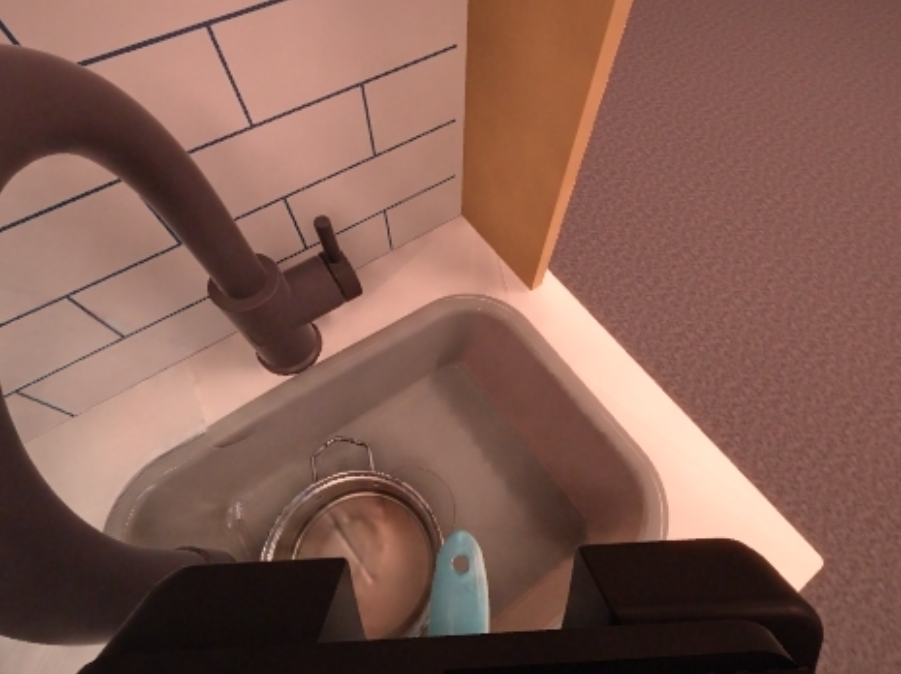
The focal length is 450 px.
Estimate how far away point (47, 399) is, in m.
0.220
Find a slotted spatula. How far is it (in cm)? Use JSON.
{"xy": [452, 591], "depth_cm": 13.9}
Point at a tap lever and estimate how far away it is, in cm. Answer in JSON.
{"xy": [320, 223], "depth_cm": 19.9}
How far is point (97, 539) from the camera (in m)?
0.088
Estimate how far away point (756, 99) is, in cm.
136.7
